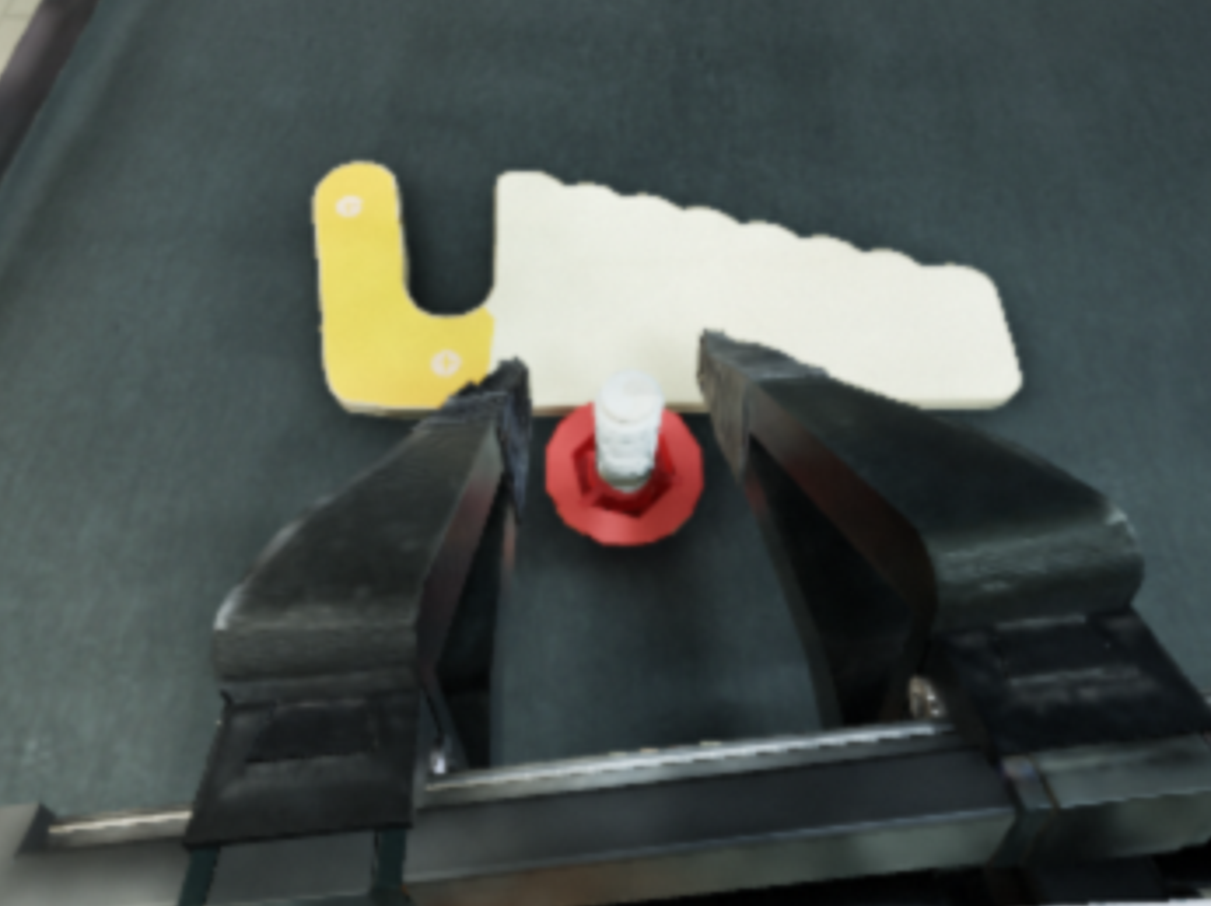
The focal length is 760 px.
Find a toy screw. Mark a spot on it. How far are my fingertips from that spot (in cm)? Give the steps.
Where the fingertips would meet: at (611, 368), depth: about 14.6 cm
Toy screw: at (631, 459), depth: about 14.3 cm
Forward = object depth - fingertip depth = 14.3 - 14.6 = -0.3 cm
Right of the fingertips: about 0.4 cm
Down from the fingertips: about 1.7 cm
Total distance = sqrt(forward^2 + right^2 + down^2) = sqrt((-0.3)^2 + 0.4^2 + 1.7^2) = 1.8 cm
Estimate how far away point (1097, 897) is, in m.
0.07
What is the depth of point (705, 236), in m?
0.20
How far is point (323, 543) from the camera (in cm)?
8.3
